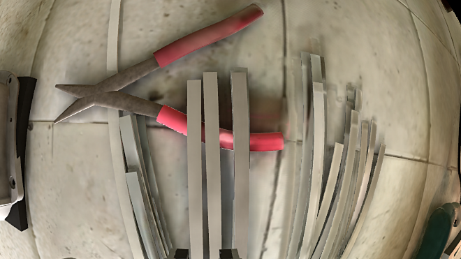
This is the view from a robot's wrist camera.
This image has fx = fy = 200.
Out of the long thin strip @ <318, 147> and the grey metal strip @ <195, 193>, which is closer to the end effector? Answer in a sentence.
Among the long thin strip @ <318, 147> and the grey metal strip @ <195, 193>, the end effector's fingertips are closer to the grey metal strip.
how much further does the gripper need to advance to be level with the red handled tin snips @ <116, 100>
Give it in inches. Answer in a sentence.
Moving straight along its axis, the tool tip reaches the level of the red handled tin snips @ <116, 100> after 0.9 inches.
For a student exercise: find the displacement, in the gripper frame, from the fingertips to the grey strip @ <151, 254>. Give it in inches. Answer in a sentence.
For the tool tip to get to the grey strip @ <151, 254>, move it 2.1 inches left, 0.6 inches down and 0.8 inches forward.
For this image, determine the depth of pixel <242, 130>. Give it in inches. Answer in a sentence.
Measured from the camera, pixel <242, 130> is 6.1 inches away.
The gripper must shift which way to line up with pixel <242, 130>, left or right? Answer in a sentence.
From the hand's current position, pixel <242, 130> is to the right.
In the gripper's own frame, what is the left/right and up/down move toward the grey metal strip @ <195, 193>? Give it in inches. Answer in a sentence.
To line the gripper up with the grey metal strip @ <195, 193> in its own frame, it should move 0.3 inches left and 2.0 inches up.
